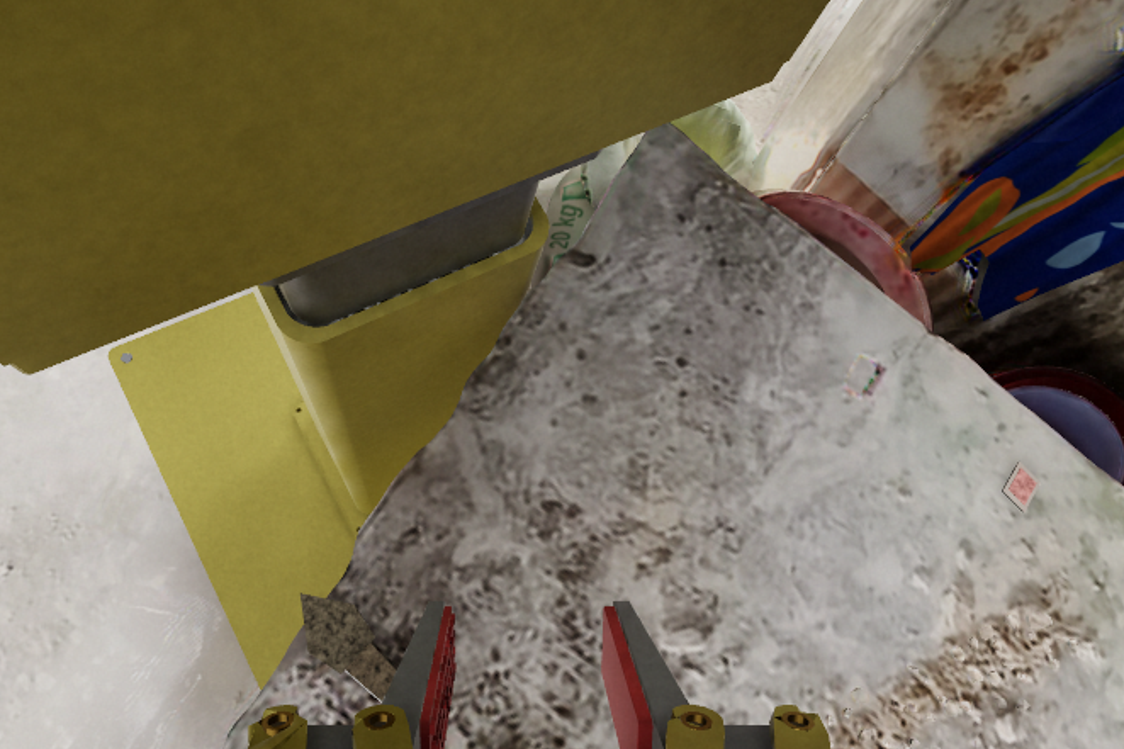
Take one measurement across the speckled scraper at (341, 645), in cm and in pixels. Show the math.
Real size ≈ 2.6 cm
Opposite edges: (328, 665), (362, 616)
Size in pixels = sqrt((362 - 328)^2 + (665 - 616)^2) = 60 px
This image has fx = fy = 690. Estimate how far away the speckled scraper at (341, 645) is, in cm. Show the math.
Distance = focal length * real size / size in pixels = 690 * 2.6 / 60 = 29.9 cm
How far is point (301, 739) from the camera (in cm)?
12.9
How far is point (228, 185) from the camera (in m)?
0.178
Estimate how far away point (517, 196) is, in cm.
29.9
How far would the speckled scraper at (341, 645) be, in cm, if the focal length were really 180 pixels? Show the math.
Distance = focal length * real size / size in pixels = 180 * 2.6 / 60 = 7.8 cm
